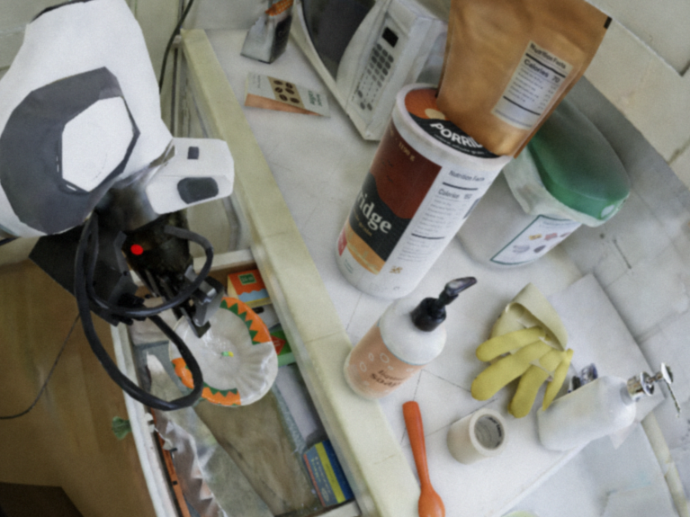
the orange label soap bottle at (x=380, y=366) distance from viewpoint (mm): 388
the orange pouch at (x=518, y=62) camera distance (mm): 303
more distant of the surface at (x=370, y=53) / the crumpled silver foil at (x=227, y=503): surface at (x=370, y=53)
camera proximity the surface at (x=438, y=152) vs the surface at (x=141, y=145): surface at (x=141, y=145)
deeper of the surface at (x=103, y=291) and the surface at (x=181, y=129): surface at (x=181, y=129)
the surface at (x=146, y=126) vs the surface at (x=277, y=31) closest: surface at (x=146, y=126)
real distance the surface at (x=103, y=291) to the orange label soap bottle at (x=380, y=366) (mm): 256
